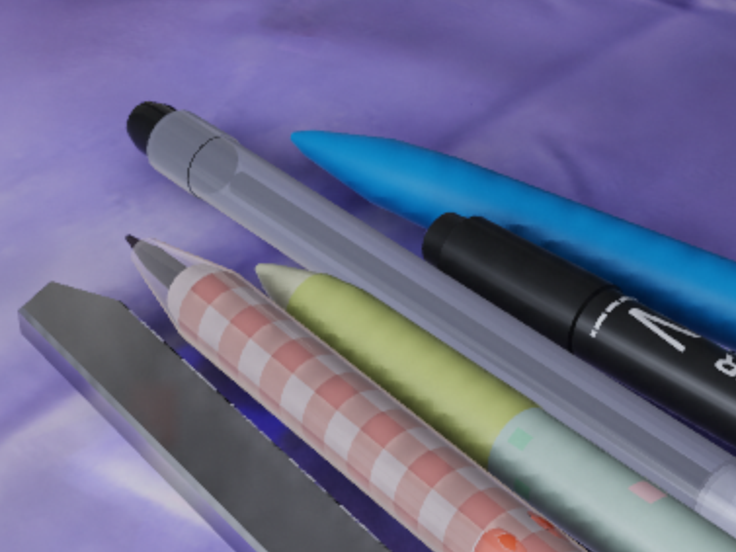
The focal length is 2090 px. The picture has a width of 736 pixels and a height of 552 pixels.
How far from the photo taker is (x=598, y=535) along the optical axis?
217 mm

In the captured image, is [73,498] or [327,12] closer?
[73,498]

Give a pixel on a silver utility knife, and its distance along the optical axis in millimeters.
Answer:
(196,428), 234 millimeters

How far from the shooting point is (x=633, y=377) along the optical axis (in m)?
0.239

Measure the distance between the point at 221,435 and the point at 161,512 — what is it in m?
0.011

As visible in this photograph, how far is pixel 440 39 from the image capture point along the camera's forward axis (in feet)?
1.032

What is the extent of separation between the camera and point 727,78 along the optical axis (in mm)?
304

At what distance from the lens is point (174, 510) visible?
0.230 m

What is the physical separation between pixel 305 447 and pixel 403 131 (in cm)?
6.9

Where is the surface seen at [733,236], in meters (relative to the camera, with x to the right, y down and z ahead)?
(0.047, -0.005, 0.271)

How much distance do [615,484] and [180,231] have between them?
8.1 centimetres

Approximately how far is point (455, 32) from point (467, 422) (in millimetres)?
102

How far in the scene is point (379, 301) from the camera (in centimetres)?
24.7

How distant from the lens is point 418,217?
270 millimetres

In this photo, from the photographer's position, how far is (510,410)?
0.748 feet

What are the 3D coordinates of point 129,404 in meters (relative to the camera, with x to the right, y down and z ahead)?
(-0.027, 0.015, 0.237)
